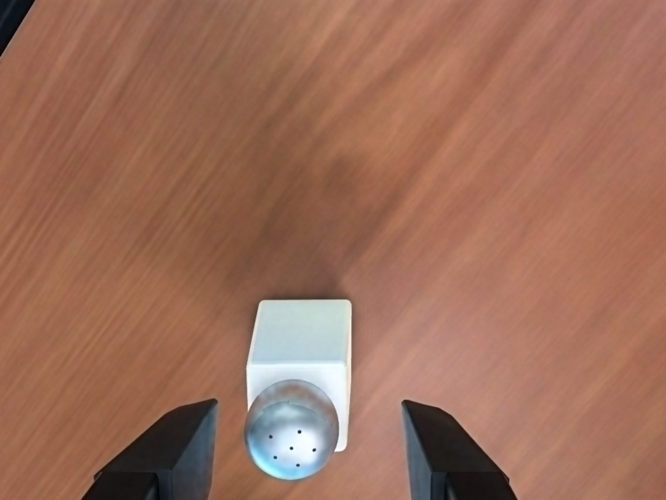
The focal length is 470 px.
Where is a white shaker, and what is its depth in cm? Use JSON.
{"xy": [319, 351], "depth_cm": 14.2}
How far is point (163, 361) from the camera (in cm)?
19.3
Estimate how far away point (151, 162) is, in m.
0.179
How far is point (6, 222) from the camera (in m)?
0.182
